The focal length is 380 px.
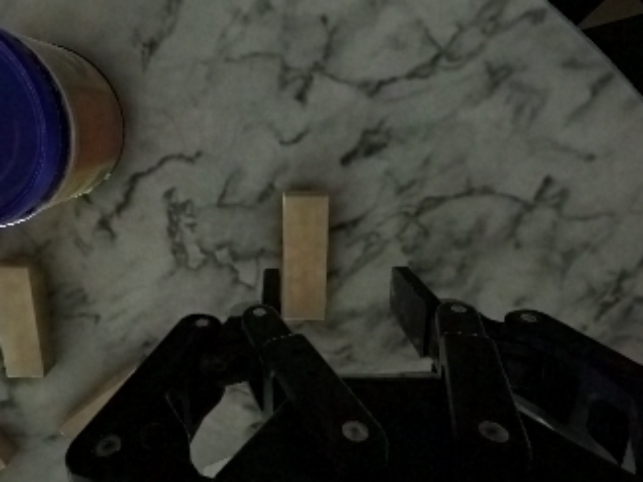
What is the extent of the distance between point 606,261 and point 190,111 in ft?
0.862

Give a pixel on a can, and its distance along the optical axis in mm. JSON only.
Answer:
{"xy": [103, 117], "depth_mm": 166}

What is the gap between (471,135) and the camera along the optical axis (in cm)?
22.7

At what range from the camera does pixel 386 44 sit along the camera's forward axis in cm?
20.3

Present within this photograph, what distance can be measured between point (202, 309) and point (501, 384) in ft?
0.609

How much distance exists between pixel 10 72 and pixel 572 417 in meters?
0.213

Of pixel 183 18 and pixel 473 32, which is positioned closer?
pixel 183 18

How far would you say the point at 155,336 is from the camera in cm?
23.9

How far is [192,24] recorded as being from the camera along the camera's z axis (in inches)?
7.20

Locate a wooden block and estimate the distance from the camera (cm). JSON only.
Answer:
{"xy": [297, 295], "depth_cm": 22.6}

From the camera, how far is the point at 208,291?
234mm

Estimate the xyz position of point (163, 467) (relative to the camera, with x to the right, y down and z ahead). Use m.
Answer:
(-0.032, 0.043, 0.072)

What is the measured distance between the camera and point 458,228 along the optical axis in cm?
24.4

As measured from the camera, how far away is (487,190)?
0.785ft

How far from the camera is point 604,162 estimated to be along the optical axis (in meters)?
0.244

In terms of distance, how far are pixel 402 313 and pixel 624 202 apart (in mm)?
173

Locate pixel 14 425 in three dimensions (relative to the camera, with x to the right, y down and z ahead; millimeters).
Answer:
(-222, 130, 245)
